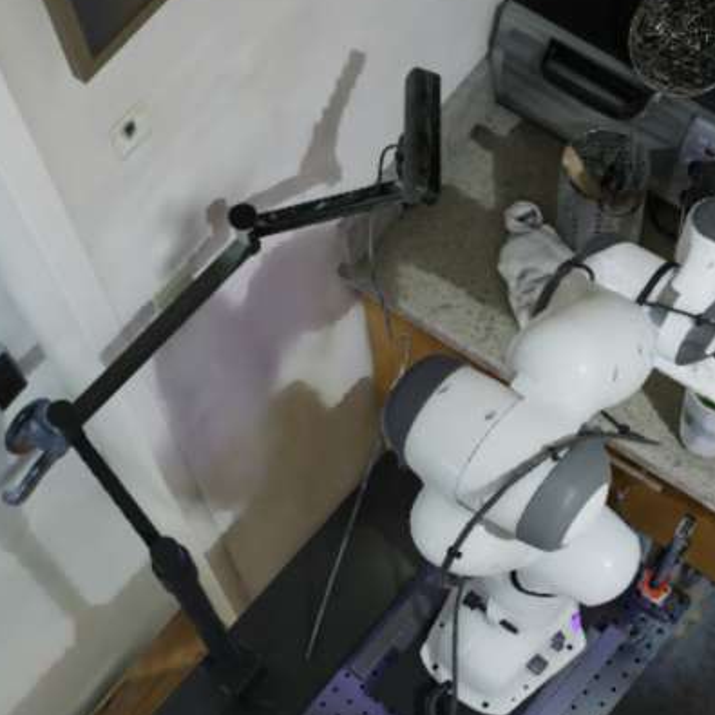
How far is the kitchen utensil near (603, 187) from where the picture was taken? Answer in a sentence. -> Seen from the camera, the kitchen utensil near (603, 187) lies at a depth of 6.7 feet.
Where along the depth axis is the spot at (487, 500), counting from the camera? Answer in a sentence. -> The camera sees the spot at (487, 500) at a depth of 4.3 feet.
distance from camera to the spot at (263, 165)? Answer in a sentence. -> The picture puts the spot at (263, 165) at a depth of 6.0 feet.
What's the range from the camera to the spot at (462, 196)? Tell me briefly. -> The depth of the spot at (462, 196) is 7.3 feet.
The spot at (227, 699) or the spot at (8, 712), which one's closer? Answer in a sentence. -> In this photo, of the spot at (8, 712) and the spot at (227, 699), the one closer to the camera is the spot at (227, 699).
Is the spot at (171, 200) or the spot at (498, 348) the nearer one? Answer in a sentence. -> From the camera's viewpoint, the closer of the spot at (171, 200) and the spot at (498, 348) is the spot at (171, 200).
